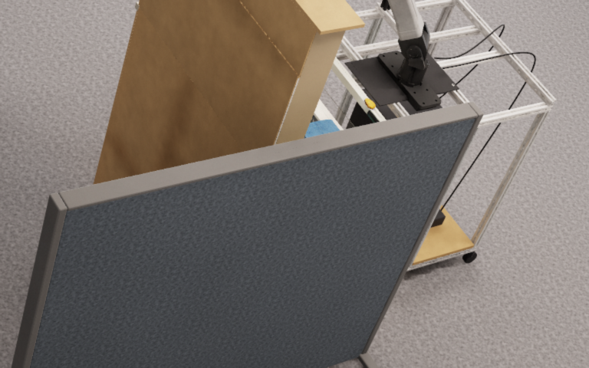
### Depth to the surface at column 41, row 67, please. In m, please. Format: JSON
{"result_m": 4.15}

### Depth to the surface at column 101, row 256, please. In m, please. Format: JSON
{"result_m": 2.72}

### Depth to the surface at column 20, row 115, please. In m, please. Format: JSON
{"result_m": 3.97}

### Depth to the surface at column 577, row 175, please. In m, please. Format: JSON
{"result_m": 4.48}

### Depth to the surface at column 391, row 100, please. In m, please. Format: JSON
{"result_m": 3.42}

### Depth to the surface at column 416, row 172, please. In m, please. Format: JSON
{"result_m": 3.13}

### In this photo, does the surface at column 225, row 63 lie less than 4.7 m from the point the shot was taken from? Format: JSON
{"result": true}

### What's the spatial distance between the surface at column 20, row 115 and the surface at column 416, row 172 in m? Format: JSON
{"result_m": 1.36}

